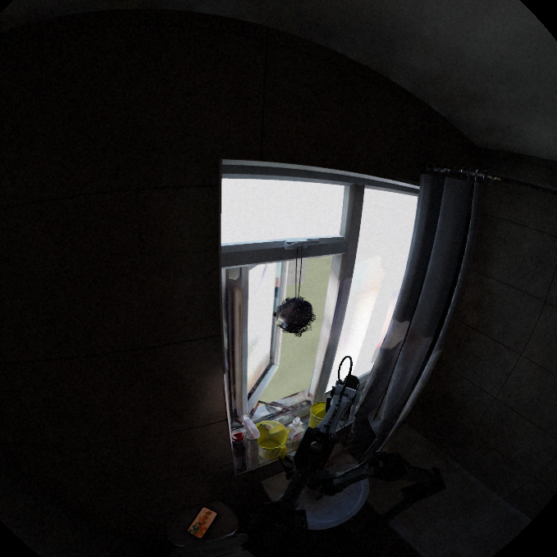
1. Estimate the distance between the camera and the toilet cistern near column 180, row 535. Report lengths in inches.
24.2 inches
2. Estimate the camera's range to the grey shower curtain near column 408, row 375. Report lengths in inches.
31.0 inches
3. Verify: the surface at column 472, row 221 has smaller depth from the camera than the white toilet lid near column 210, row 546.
Yes
